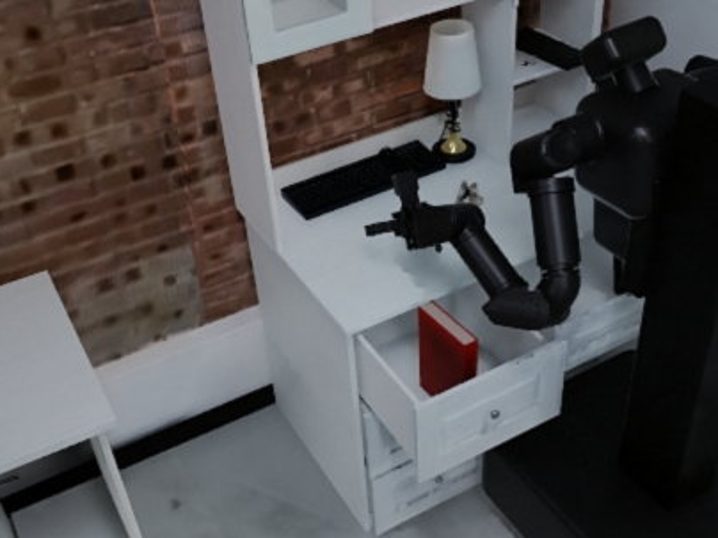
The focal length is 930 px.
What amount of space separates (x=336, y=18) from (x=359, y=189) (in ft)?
1.827

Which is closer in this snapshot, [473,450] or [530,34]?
[473,450]

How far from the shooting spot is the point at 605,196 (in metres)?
1.866

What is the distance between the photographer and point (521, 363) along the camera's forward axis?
200.3 cm

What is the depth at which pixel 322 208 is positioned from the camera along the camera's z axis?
2.451 m

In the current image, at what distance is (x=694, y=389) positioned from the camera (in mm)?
1920

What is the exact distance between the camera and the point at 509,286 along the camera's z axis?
5.870 ft

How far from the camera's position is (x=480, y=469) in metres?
2.578

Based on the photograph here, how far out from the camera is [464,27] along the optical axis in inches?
97.62

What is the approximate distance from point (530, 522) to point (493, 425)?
1.291 ft

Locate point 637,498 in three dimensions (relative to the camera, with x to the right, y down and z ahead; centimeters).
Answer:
(66.0, 54.4, 219.5)

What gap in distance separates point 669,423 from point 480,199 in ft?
2.519

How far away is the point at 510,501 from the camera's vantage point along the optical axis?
2378 millimetres

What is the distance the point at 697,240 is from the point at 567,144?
12.02 inches

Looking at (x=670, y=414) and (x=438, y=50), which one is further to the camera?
(x=438, y=50)

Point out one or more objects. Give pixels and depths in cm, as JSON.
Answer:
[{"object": "black case", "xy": [557, 48], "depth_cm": 250.1}, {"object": "black keyboard", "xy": [363, 185], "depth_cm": 251.2}, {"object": "table lamp", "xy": [452, 70], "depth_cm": 243.7}]

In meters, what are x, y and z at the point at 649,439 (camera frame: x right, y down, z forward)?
(0.665, 0.390, 2.118)

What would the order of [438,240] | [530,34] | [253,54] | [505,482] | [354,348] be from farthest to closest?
[530,34]
[505,482]
[354,348]
[253,54]
[438,240]
